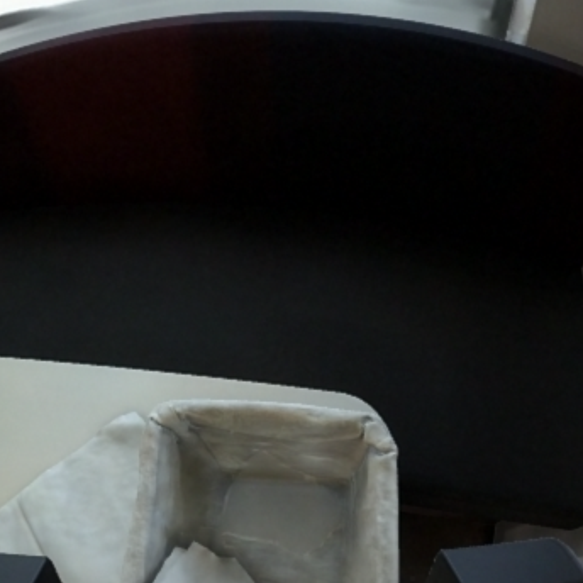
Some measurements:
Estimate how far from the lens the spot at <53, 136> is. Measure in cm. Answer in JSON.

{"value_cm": 79.1}

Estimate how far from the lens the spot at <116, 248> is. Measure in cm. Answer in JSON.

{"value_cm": 81.9}

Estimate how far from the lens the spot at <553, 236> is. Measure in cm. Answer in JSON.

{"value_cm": 75.7}

